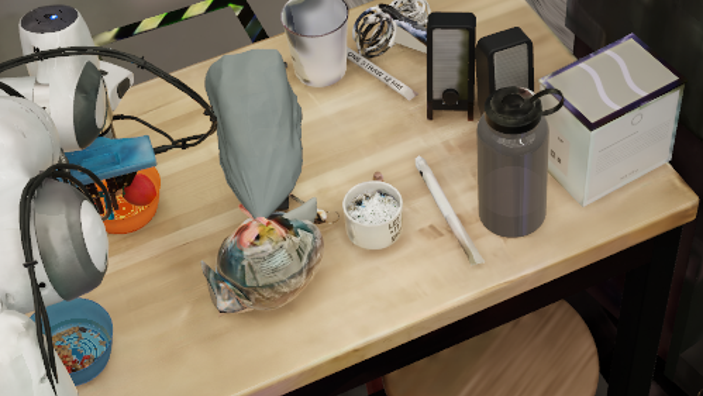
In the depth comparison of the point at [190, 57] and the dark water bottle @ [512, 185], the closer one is the dark water bottle @ [512, 185].
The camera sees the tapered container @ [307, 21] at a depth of 1.97m.
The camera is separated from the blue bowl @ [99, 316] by 1.68m.
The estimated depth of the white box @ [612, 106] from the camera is 1.69m.
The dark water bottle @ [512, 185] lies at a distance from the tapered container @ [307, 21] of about 0.48m.
